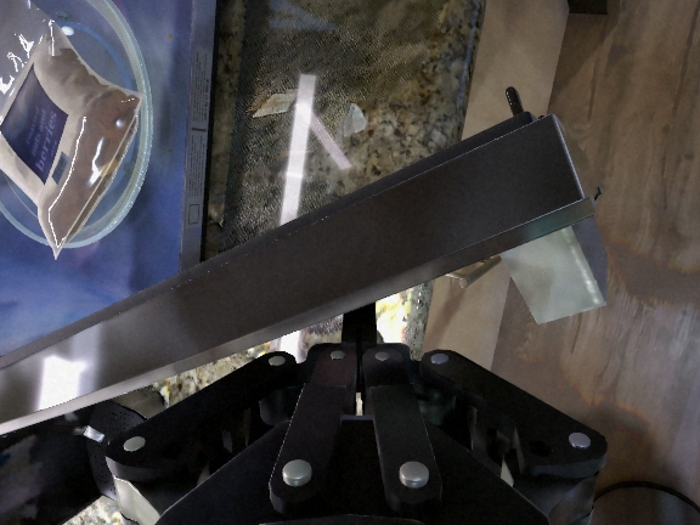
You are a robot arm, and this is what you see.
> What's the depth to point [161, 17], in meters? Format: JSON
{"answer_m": 0.475}
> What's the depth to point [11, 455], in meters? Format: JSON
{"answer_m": 0.550}
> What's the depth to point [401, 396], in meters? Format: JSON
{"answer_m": 0.146}
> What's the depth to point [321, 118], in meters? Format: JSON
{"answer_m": 0.481}
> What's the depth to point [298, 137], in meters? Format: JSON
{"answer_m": 0.494}
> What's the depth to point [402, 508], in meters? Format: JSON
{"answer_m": 0.115}
